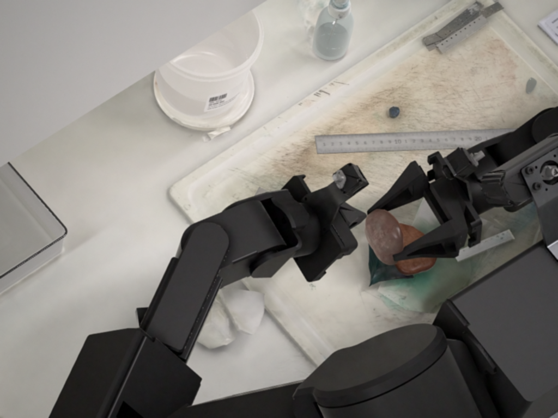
Operator: Depth of the perforated metal strip at column 458, row 35 from the viewer? (Unit: m)
Robot: Estimated at 2.3 m.
Operator: What's the as-the-crow-flies distance from the perforated metal strip at column 458, row 35 to the clear spray bottle at column 325, row 45? (Unit: m)
Robot: 0.2 m or so.
Operator: How far into the scene is the light grey metal strip at column 476, row 250, counting from the camera? (Unit: m)
Robot: It's 2.1 m away.
Operator: Tell me the distance from the viewpoint to the spot at column 317, row 358. (Unit: m)
Robot: It's about 2.0 m away.
